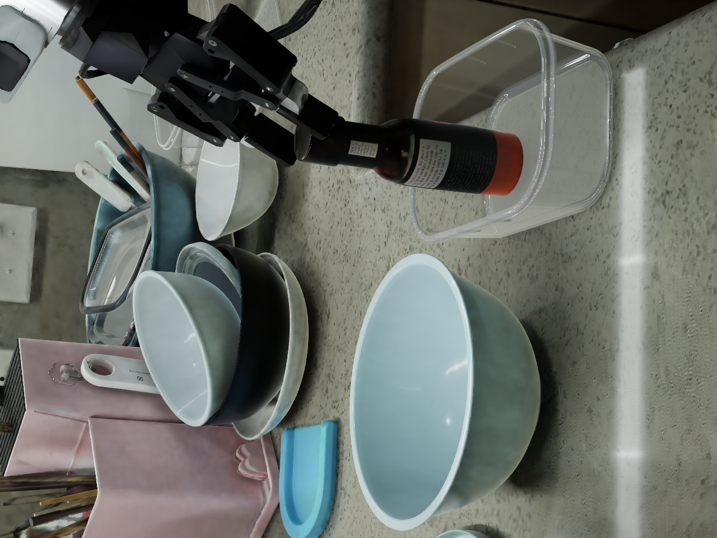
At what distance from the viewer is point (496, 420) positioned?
0.953 m

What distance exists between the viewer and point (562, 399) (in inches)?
38.96

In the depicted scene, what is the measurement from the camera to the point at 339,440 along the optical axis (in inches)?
51.68

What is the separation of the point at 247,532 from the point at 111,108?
61.7 cm

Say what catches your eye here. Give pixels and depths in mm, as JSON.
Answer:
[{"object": "light blue bowl", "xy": [165, 320], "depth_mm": 1458}, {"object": "dark sauce bottle", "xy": [395, 140], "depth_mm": 1025}]

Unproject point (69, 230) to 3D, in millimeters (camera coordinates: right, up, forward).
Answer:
(-356, 48, 1865)

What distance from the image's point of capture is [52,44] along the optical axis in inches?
72.02

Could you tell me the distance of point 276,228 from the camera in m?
1.513

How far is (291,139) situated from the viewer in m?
1.041

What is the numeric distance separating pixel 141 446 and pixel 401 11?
0.475 meters

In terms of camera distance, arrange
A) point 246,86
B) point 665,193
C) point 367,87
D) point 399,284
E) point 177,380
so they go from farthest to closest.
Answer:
point 177,380 > point 367,87 > point 399,284 > point 246,86 > point 665,193

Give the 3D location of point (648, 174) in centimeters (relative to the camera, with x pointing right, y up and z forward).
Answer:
(17.8, 5.8, 92.7)

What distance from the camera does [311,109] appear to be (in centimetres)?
98.5

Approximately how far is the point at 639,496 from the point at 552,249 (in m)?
0.196

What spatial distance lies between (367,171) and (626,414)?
18.37 inches

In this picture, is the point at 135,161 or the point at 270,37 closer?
the point at 270,37

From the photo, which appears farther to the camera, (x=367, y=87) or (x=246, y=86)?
(x=367, y=87)

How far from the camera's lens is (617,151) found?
962mm
